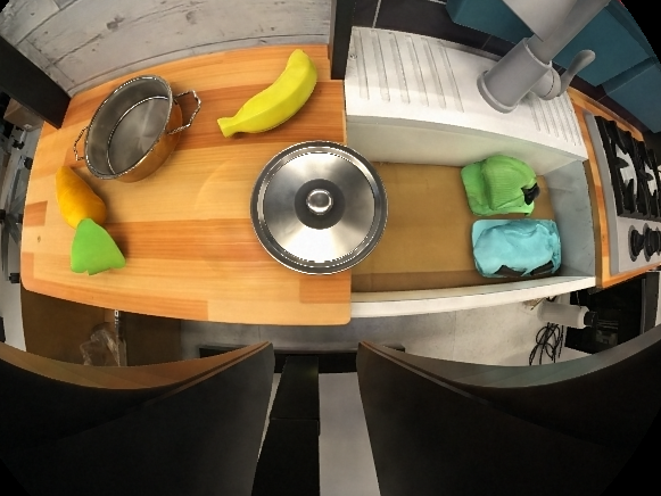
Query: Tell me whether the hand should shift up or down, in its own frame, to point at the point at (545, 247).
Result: down
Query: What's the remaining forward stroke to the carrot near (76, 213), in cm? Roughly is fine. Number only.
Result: 8
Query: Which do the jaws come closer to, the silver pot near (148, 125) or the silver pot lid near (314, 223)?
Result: silver pot lid
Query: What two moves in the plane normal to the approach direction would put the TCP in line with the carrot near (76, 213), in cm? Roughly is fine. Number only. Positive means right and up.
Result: -19, 3
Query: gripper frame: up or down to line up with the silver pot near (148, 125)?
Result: up
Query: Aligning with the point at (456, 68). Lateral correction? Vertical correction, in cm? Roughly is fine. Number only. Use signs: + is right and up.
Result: 14, 14
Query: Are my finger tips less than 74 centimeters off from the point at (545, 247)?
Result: Yes
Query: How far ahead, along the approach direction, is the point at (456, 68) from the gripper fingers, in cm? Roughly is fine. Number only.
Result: 20
